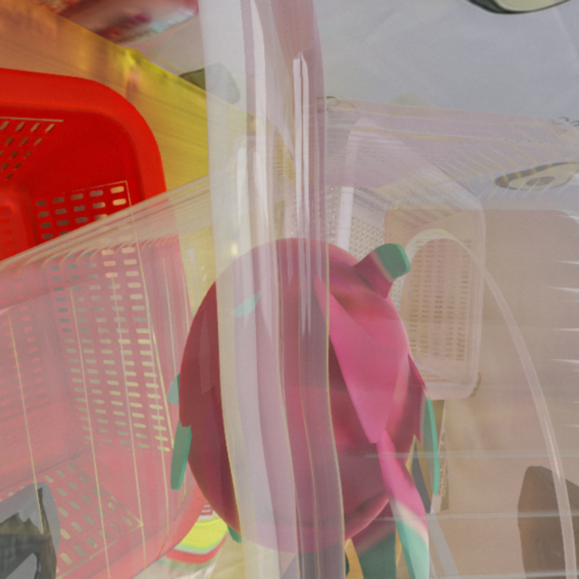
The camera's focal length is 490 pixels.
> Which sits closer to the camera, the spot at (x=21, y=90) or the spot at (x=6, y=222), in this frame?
spot at (x=21, y=90)
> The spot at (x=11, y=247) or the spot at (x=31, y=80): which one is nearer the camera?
spot at (x=31, y=80)
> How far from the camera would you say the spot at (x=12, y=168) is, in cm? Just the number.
27.4
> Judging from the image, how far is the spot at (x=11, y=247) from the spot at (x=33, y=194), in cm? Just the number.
3.6
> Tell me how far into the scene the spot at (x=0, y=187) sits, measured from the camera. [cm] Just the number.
29.2
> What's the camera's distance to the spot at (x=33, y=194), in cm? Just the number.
30.0
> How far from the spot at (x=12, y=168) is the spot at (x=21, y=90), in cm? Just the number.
7.4
